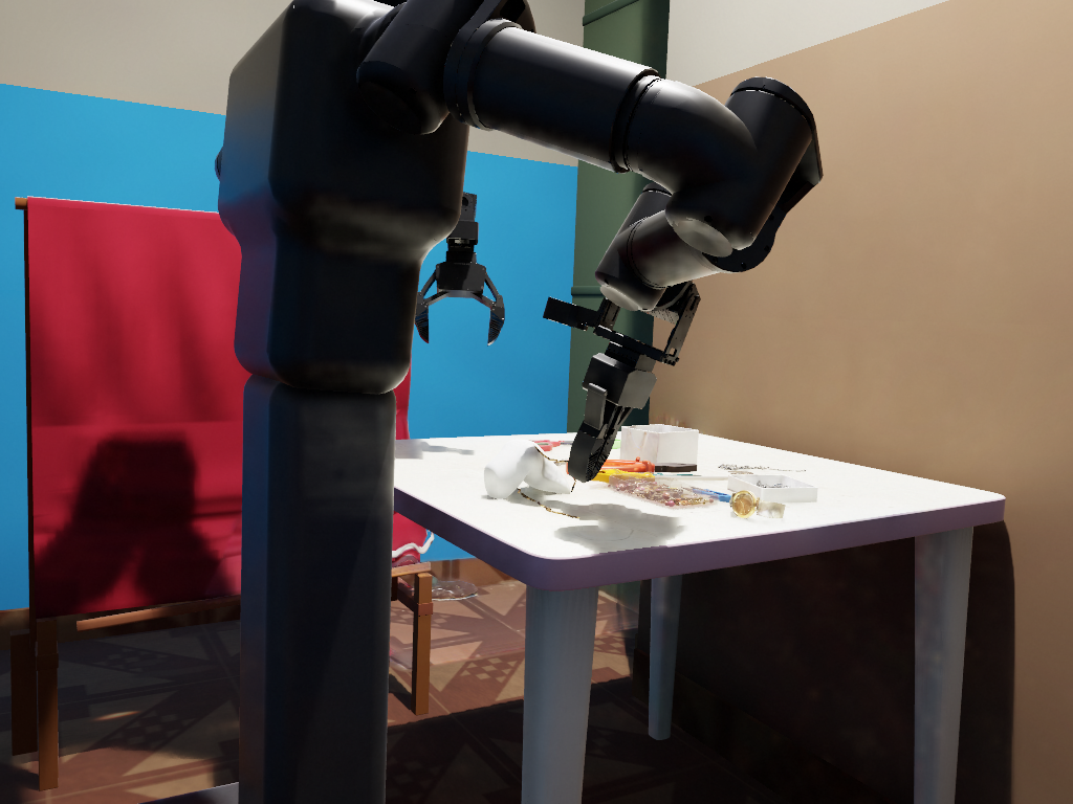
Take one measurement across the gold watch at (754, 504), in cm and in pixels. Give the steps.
Real span ≈ 6.3 cm
Endpoints: (729, 504), (782, 504)
Span in pixels = 782 - 729 = 53 px
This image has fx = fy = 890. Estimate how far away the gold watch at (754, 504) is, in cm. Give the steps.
Depth = focal length * real span / span in pixels = 890 * 6.3 / 53 = 105.8 cm
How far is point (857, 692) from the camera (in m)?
1.57
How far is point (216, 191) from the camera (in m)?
2.45
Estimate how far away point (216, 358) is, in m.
1.75
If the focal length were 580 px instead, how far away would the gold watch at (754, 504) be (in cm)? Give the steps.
Depth = focal length * real span / span in pixels = 580 * 6.3 / 53 = 68.9 cm
